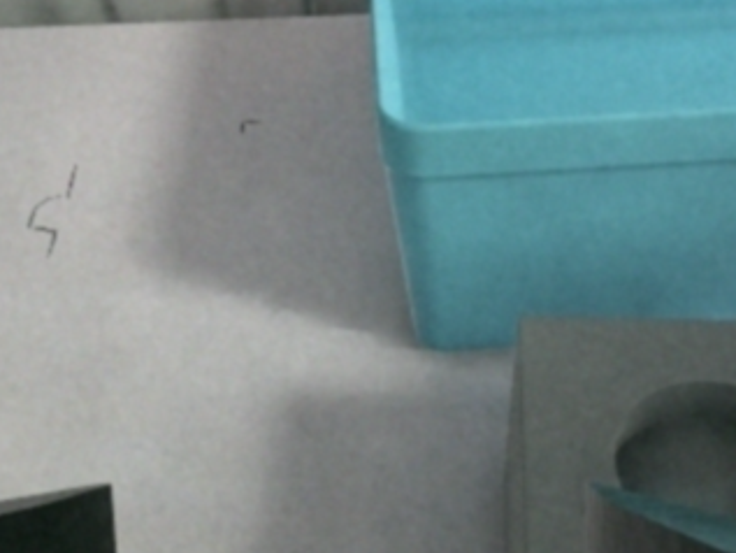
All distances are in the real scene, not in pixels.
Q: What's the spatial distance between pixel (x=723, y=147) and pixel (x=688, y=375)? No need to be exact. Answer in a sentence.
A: I get 8 centimetres.
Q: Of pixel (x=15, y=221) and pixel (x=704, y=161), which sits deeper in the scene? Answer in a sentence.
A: Pixel (x=15, y=221) lies farther out.
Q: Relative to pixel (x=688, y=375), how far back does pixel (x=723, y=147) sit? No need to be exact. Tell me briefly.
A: By about 4 centimetres.
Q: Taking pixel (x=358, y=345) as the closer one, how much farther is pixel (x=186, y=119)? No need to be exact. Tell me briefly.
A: Around 12 centimetres, I think.
